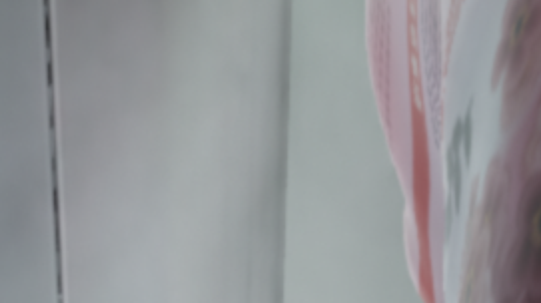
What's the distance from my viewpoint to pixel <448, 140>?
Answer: 0.126 m
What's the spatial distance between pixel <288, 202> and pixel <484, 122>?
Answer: 0.290 m
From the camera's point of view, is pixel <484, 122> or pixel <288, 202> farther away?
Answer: Pixel <288, 202>
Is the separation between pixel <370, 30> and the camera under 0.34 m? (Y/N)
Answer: Y
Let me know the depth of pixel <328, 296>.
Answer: 0.405 m
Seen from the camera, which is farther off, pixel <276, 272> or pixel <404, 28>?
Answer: Pixel <276, 272>
